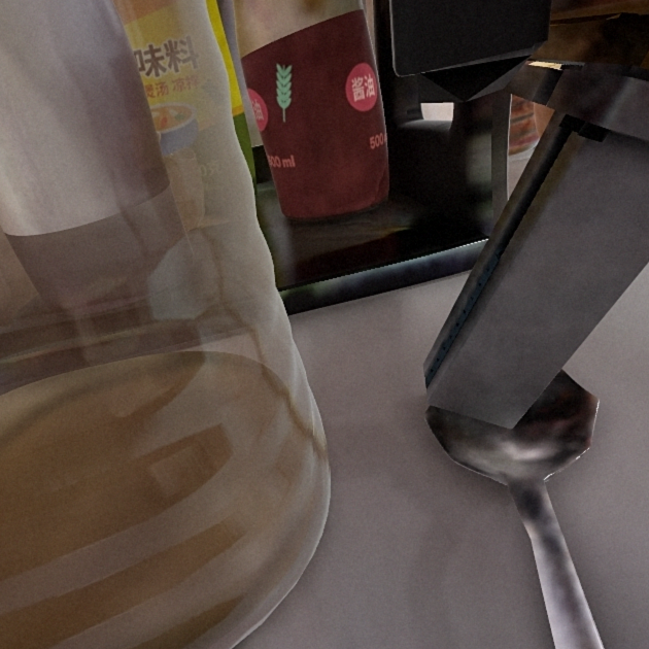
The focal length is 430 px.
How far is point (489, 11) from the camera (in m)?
0.067
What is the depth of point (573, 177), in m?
0.078
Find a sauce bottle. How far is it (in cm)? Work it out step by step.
Pixel: (336, 139)
Endpoints: (236, 39), (364, 10)
Apparent size = √((364 - 236)² + (39 - 10)²) = 131 px
Real size ≈ 7.2 cm
Distance from the camera = focal length × real size / apparent size = 430 × 7.2 / 131 = 23.6 cm
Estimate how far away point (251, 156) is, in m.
0.351
